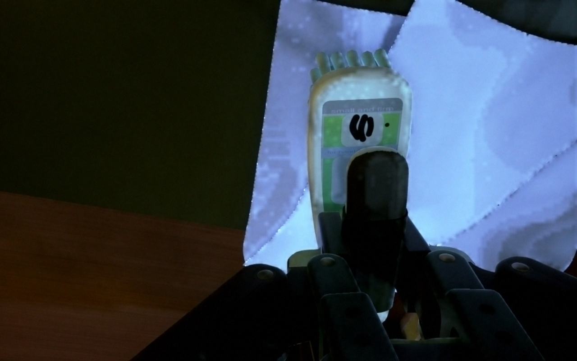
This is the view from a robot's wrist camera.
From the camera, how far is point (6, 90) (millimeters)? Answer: 210 mm from the camera.
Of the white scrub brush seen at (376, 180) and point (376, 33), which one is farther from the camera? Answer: Point (376, 33) is further.
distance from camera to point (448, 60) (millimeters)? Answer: That's 202 mm.
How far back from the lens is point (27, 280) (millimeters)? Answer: 1389 mm, roughly.
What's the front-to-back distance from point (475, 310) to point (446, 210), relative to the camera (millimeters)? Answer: Around 164 mm deeper.
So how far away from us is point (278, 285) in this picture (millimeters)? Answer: 115 mm from the camera.
